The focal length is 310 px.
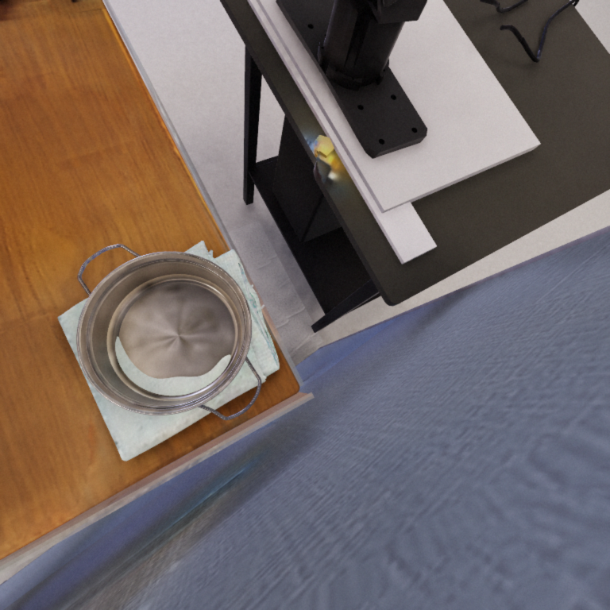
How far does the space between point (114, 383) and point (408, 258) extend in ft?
0.805

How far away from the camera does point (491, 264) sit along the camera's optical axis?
1.141 meters

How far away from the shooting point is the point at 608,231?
19.5cm

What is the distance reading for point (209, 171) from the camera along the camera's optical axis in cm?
100.6

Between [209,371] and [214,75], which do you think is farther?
[214,75]

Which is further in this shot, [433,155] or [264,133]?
[264,133]

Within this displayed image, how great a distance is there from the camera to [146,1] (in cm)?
111.2

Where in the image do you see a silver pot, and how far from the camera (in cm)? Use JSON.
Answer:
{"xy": [140, 299], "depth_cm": 21.7}

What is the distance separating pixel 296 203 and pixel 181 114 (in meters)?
0.636

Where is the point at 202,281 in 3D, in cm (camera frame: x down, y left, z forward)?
(-1.7, 7.4, 22.6)

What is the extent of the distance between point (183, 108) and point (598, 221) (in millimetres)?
1685

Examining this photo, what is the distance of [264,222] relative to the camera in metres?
1.003

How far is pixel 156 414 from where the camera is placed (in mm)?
174

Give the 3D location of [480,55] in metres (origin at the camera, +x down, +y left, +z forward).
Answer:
(-0.286, -0.201, 0.358)

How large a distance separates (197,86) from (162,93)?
11.9 centimetres

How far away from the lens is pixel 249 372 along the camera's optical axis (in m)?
0.219

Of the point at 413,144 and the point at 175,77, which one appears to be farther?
the point at 175,77

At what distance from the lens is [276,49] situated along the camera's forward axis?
0.312 meters
